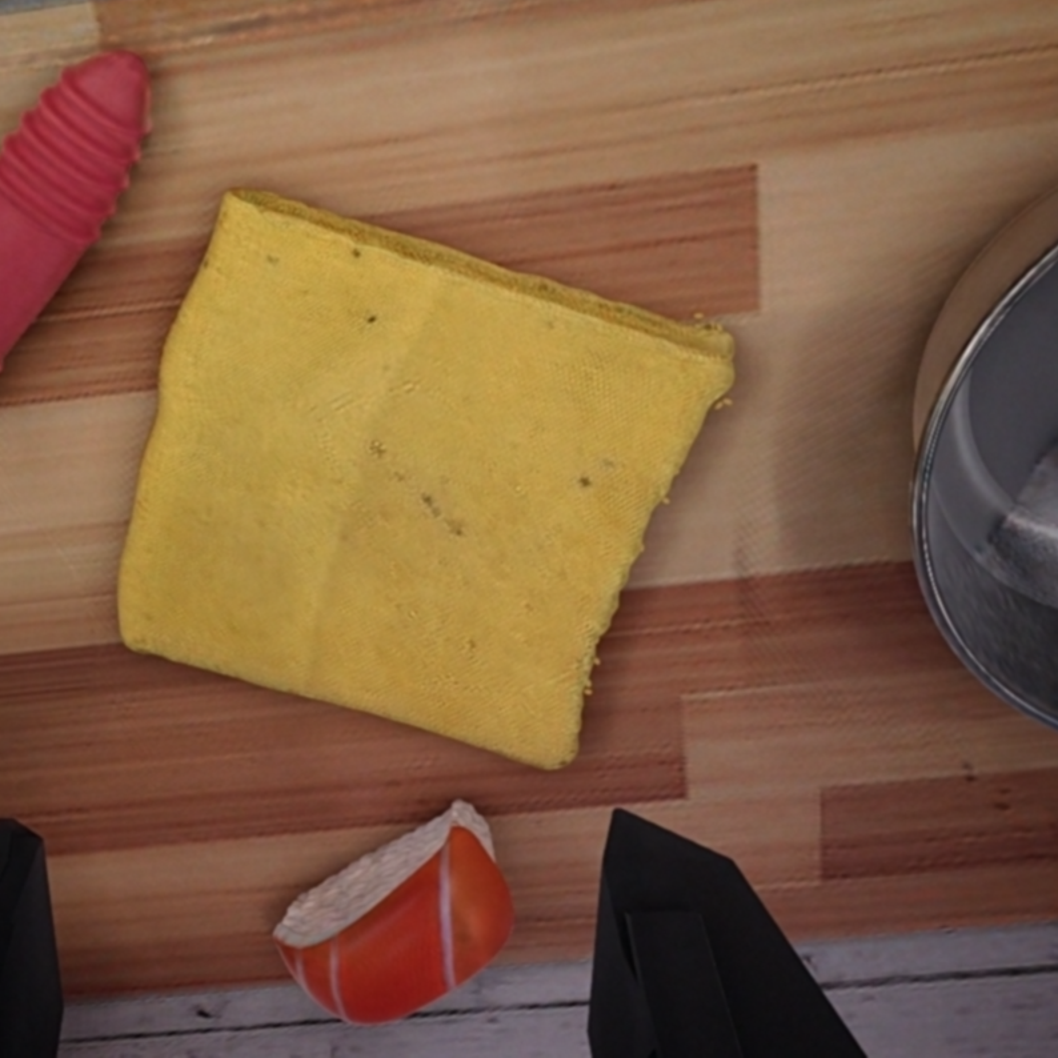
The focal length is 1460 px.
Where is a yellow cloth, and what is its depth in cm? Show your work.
Position in the image: (445, 428)
Edge pixels: (157, 408), (642, 550)
Size in pixels = √((642 − 157)² + (550 − 408)²) = 505 px
True size ≈ 10.2 cm
Depth = focal length × true size / size in pixels = 1460 × 10.2 / 505 = 29.5 cm
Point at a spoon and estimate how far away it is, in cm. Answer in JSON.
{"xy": [72, 164], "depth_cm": 26.1}
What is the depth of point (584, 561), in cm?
29.9
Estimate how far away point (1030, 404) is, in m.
0.289
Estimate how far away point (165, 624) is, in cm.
30.7
